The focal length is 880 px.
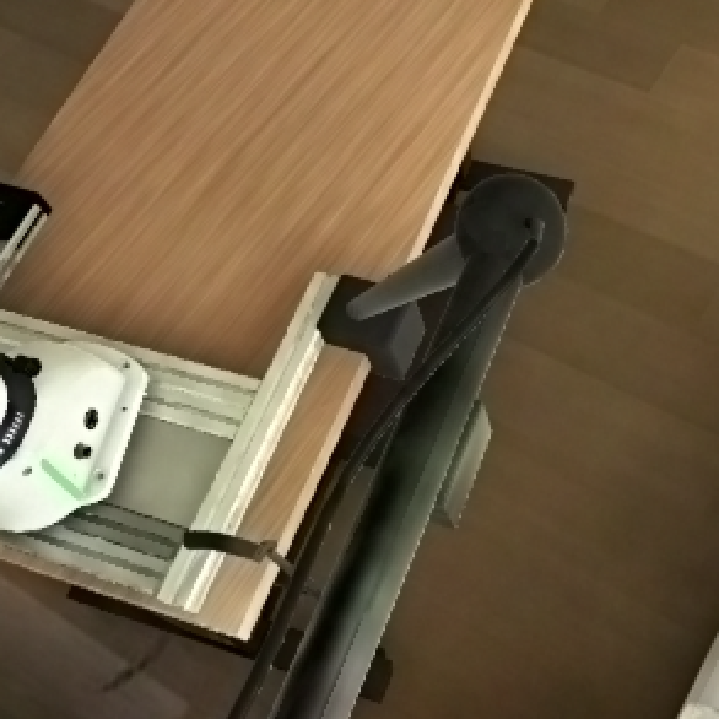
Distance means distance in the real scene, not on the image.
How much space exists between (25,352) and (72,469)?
0.441ft

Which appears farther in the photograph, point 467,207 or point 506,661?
point 506,661

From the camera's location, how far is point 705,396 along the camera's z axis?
1.64 metres

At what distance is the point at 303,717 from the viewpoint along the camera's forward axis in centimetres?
28.7

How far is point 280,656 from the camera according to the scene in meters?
1.51

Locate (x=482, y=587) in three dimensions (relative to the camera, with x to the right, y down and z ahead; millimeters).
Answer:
(224, 415, 1571)

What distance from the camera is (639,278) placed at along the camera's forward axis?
5.911 ft

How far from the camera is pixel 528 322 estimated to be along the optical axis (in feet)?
5.95

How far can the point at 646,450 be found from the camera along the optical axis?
1.62 meters

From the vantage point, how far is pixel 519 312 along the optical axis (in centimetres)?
183.0

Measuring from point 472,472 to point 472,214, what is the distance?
0.342 ft

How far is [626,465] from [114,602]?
0.95 m

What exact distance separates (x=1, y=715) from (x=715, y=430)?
1.40 meters

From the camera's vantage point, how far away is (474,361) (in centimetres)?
33.8

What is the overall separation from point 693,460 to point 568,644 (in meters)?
0.42

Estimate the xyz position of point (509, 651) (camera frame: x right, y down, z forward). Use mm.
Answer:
(263, 513, 1504)

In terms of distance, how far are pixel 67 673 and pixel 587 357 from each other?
1137mm

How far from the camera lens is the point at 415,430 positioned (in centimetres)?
32.6

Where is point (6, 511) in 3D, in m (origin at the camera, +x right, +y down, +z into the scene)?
(-0.349, 0.157, 0.972)
